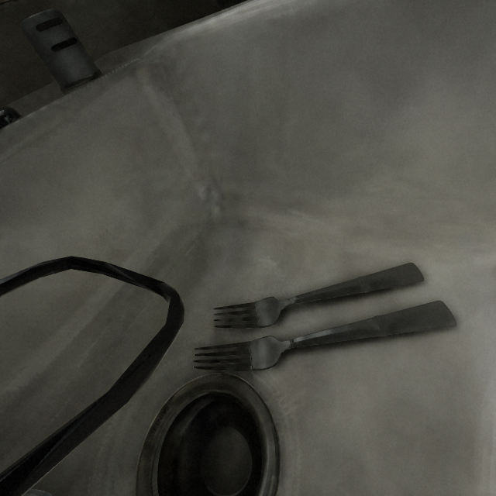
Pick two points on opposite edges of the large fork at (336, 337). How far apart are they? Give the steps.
True size: about 19.4 cm
Edges: (208, 363), (453, 314)
Apparent size = sqrt((453 - 208)^2 + (363 - 314)^2) = 250 px
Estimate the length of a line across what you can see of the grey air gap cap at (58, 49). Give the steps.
True size: about 4.0 cm
Edges: (42, 60), (77, 37)
Apparent size = sqrt((77 - 42)^2 + (60 - 37)^2) = 42 px
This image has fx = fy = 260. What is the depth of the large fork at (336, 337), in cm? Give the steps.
Depth = focal length * true size / apparent size = 260 * 19.4 / 250 = 20.2 cm
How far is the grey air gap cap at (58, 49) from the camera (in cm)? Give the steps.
Depth = focal length * true size / apparent size = 260 * 4.0 / 42 = 24.8 cm
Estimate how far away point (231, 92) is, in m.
0.262
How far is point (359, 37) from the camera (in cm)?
17.8
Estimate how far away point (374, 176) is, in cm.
23.4
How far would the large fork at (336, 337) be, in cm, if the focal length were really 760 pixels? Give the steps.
Depth = focal length * true size / apparent size = 760 * 19.4 / 250 = 59.0 cm
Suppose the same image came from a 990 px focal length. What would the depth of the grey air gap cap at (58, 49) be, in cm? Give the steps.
Depth = focal length * true size / apparent size = 990 * 4.0 / 42 = 94.3 cm
